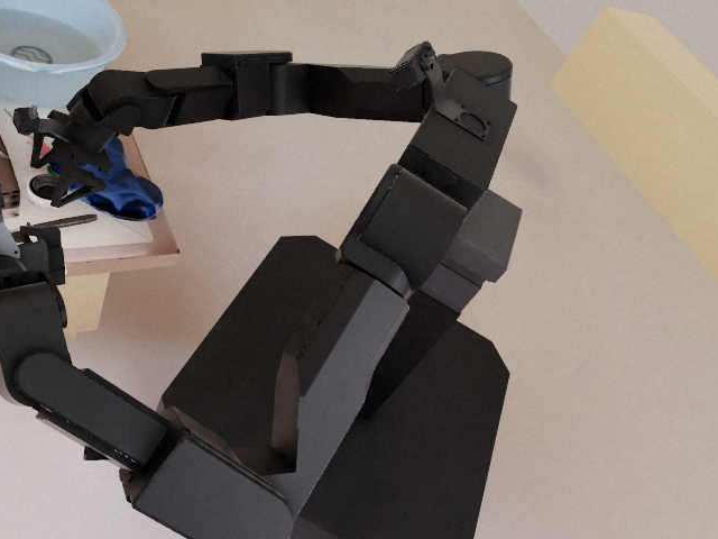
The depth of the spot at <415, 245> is 28 inches.
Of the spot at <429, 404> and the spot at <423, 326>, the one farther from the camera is the spot at <429, 404>.
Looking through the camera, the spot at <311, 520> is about 42 inches away.
